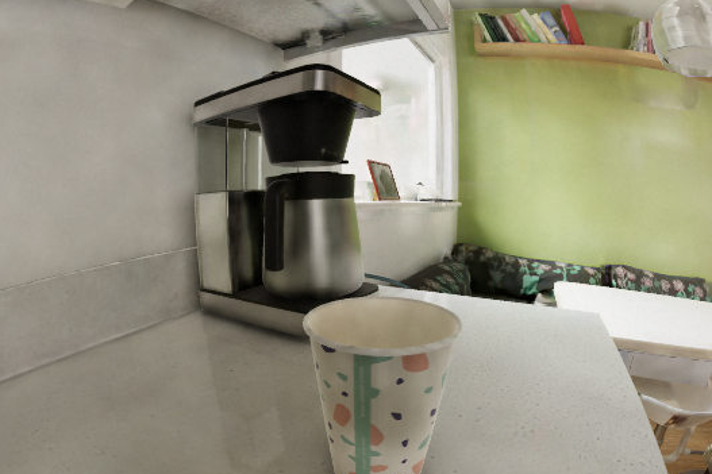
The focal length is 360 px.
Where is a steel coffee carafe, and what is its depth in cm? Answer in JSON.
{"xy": [312, 226], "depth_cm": 46.1}
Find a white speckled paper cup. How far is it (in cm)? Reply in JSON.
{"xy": [377, 430], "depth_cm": 17.8}
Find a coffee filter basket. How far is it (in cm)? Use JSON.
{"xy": [288, 134], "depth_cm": 42.9}
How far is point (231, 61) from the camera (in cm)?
55.7
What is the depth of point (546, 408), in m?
0.283
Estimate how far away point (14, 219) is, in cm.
29.1
